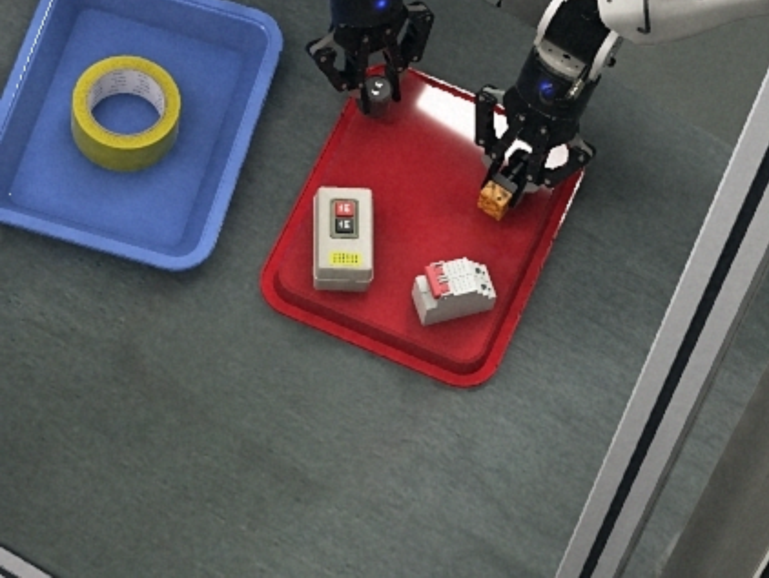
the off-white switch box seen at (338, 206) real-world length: 0.3ft.
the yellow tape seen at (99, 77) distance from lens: 9.9ft.
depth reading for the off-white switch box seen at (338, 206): 9.7ft.
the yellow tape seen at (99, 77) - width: 0.4ft.
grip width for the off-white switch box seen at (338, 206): 0.2ft.
